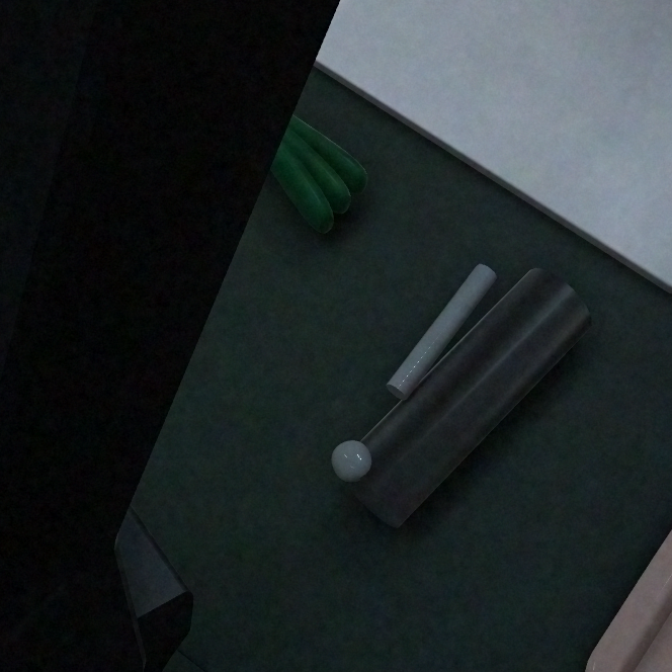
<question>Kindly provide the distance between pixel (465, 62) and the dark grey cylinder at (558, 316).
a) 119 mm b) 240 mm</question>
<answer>a</answer>
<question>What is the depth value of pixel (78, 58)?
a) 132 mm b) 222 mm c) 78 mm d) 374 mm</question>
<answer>a</answer>
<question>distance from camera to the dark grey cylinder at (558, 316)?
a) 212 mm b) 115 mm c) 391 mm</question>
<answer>c</answer>
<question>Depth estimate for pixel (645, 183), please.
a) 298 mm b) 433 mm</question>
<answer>b</answer>
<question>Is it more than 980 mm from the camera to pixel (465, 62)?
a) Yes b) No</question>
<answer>b</answer>
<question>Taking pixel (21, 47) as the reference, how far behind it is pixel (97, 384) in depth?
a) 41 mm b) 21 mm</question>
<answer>a</answer>
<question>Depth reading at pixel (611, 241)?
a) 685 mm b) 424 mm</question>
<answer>b</answer>
